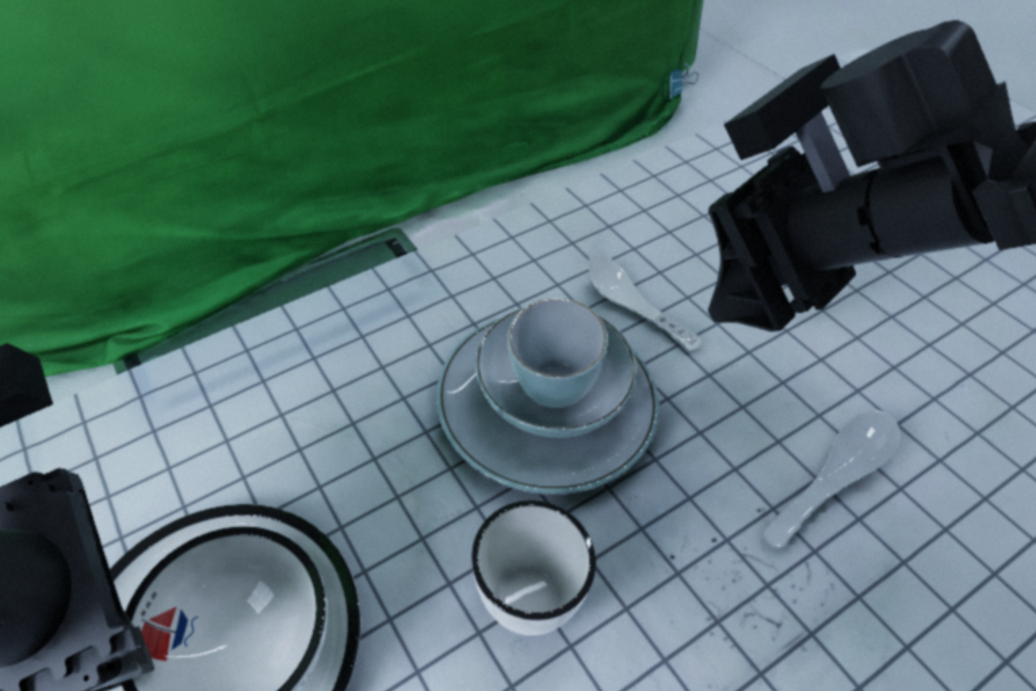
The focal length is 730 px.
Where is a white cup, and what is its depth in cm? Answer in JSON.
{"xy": [530, 587], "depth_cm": 50.4}
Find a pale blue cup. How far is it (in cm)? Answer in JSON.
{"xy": [578, 343], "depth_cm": 58.6}
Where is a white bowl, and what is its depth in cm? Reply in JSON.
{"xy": [226, 594], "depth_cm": 45.0}
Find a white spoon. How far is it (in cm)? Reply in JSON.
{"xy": [864, 455], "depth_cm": 56.8}
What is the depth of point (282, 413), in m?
0.608
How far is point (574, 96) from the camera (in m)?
0.771
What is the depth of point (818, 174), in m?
0.459
